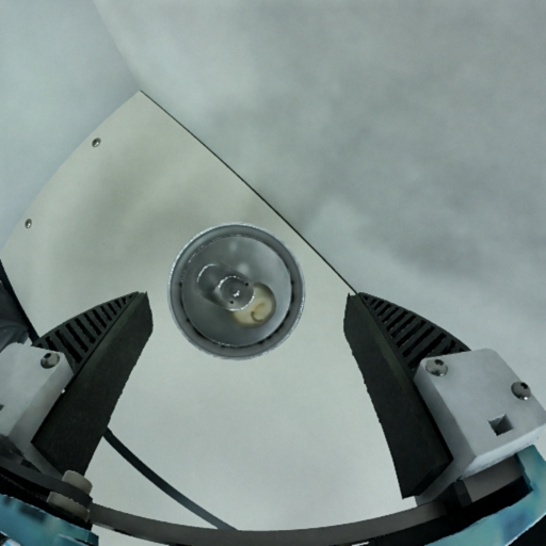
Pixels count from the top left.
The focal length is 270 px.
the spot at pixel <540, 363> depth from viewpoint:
3.2 in.
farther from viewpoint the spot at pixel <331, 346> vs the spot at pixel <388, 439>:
The spot at pixel <331, 346>.
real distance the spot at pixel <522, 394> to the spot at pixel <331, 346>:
8.4 in.
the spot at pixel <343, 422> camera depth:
9.8 in.
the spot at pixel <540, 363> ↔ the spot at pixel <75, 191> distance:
16.9 in.
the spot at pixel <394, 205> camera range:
4.3 in.
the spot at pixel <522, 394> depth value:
1.8 in.
